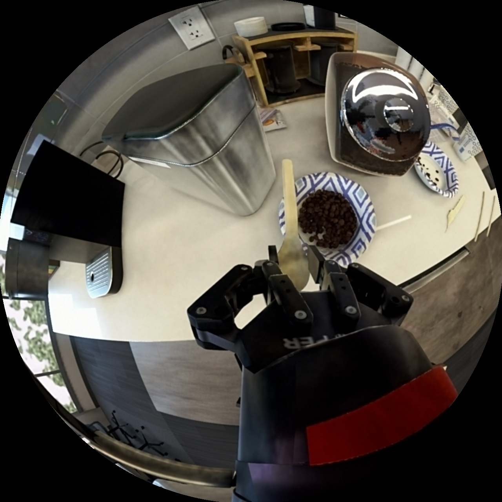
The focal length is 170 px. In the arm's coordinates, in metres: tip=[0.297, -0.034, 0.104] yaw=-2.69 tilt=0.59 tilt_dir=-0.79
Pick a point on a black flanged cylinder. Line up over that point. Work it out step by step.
Black flanged cylinder: pixel (279, 77)
Going straight down, the gripper lands at: (292, 263)
Error right in the image ≈ 0.019 m (as if seen from straight overhead; perspective puts the point's pixel left of the landing spot)
Error up in the image ≈ 0.414 m
Image right, in the arm's axes = (cos(yaw), sin(yaw)) = (cos(-2.69), sin(-2.69)) = (-0.900, -0.436)
Image up, in the arm's axes = (-sin(yaw), cos(yaw)) = (0.436, -0.900)
Move = error right × image right + error up × image up = 0.019 × (-0.900, -0.436) + 0.414 × (0.436, -0.900) = (0.163, -0.381) m
Target = tip + move = (0.297, -0.034) + (0.163, -0.381) = (0.460, -0.415) m
Length of the move = √(0.163² + (-0.381)²) = 0.414 m
Lined up already (within 0.02 m)? 0.414 ≥ 0.02, so no
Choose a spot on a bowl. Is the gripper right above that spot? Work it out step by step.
Bowl: pixel (428, 164)
Going straight down, the gripper lands at: (292, 263)
Error right in the image ≈ 0.356 m
Error up in the image ≈ 0.210 m
Image right, in the arm's axes = (cos(yaw), sin(yaw)) = (cos(-2.69), sin(-2.69)) = (-0.900, -0.436)
Image up, in the arm's axes = (-sin(yaw), cos(yaw)) = (0.436, -0.900)
Move = error right × image right + error up × image up = 0.356 × (-0.900, -0.436) + 0.210 × (0.436, -0.900) = (-0.229, -0.344) m
Target = tip + move = (0.297, -0.034) + (-0.229, -0.344) = (0.068, -0.378) m
Length of the move = √((-0.229)² + (-0.344)²) = 0.413 m
Lined up (within 0.02 m)? 0.413 ≥ 0.02, so no
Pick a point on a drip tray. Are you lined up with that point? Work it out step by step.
Drip tray: pixel (109, 268)
Going straight down, the gripper lands at: (292, 263)
Error right in the image ≈ -0.438 m
Error up in the image ≈ -0.016 m
Image right, in the arm's axes = (cos(yaw), sin(yaw)) = (cos(-2.69), sin(-2.69)) = (-0.900, -0.436)
Image up, in the arm's axes = (-sin(yaw), cos(yaw)) = (0.436, -0.900)
Move = error right × image right + error up × image up = -0.438 × (-0.900, -0.436) + (-0.016) × (0.436, -0.900) = (0.387, 0.205) m
Target = tip + move = (0.297, -0.034) + (0.387, 0.205) = (0.684, 0.171) m
Length of the move = √(0.387² + 0.205²) = 0.438 m
Lined up (within 0.02 m)? 0.438 ≥ 0.02, so no
